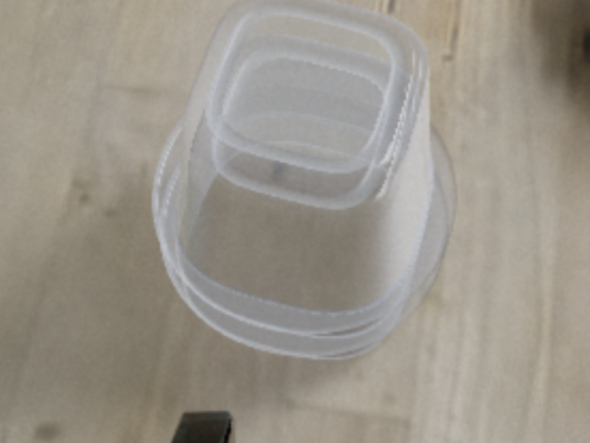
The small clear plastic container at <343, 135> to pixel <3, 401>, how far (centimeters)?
12.1 centimeters
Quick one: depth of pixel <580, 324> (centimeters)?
29.6 centimeters
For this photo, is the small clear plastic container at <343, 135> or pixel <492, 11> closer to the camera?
The small clear plastic container at <343, 135>
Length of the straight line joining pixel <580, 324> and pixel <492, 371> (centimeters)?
2.8 centimeters
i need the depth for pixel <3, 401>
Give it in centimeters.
28.7 centimeters
